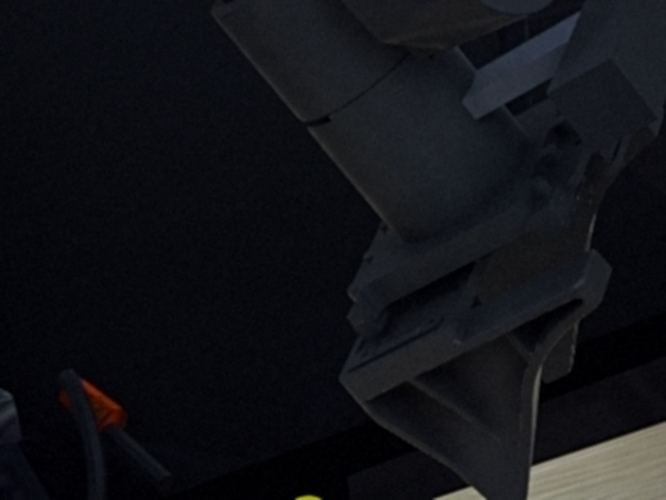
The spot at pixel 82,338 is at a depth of 1.3 meters.
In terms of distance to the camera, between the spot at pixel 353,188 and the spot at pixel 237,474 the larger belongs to the spot at pixel 353,188.
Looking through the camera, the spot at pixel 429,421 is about 0.8 meters away.
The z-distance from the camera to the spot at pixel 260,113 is 1.5 meters.
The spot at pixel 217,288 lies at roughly 1.3 meters from the camera.
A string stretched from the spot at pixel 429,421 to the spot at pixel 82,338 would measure 0.5 meters.
